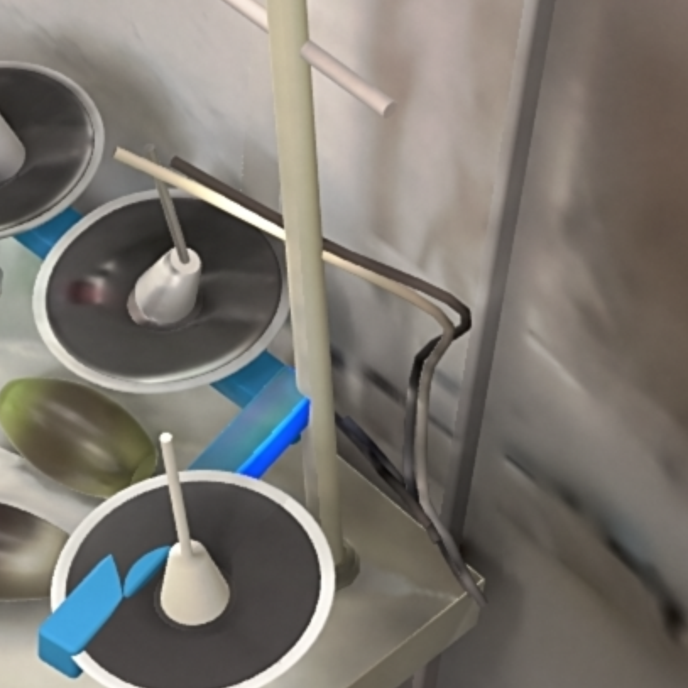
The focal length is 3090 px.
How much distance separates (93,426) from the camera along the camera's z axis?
1.51m

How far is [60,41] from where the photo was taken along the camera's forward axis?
1.66m

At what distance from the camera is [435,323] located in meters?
1.51

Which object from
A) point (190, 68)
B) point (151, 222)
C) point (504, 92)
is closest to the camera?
point (504, 92)

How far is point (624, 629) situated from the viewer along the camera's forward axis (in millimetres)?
1562

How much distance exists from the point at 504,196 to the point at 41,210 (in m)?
0.23

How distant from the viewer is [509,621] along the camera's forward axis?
164.2 cm

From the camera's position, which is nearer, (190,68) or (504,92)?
(504,92)

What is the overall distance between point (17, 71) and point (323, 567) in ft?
1.17

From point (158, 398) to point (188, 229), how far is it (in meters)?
0.13

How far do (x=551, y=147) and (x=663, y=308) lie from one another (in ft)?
0.29

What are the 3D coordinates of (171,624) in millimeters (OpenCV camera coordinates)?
(-74, 121, 1329)

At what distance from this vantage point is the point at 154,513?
1355mm

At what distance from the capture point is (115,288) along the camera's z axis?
1.47 metres

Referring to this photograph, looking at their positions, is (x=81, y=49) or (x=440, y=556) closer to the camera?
(x=440, y=556)

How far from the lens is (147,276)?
145.0 cm

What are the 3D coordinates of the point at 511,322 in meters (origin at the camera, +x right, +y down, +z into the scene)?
(0.081, -0.011, 1.487)
